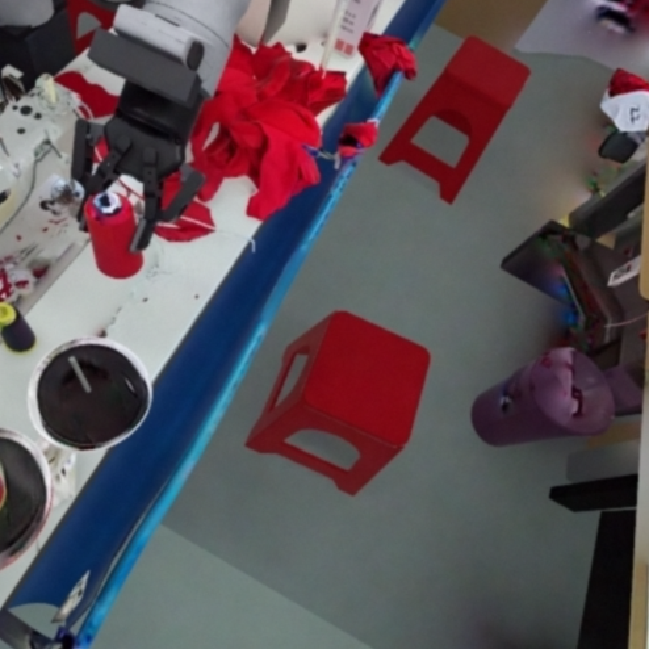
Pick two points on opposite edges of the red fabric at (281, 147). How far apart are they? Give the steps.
Physical size: about 23.2 cm
Endpoints: (280, 98), (284, 206)
Apparent size = sqrt((284 - 280)^2 + (206 - 98)^2) = 108 px
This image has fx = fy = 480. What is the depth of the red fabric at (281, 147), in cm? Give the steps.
Distance = focal length * physical size / apparent size = 480 * 23.2 / 108 = 103.1 cm
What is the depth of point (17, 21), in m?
1.04
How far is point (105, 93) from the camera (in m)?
1.02
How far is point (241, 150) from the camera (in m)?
0.99
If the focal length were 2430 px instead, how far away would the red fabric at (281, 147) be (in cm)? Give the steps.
Distance = focal length * physical size / apparent size = 2430 * 23.2 / 108 = 522.0 cm
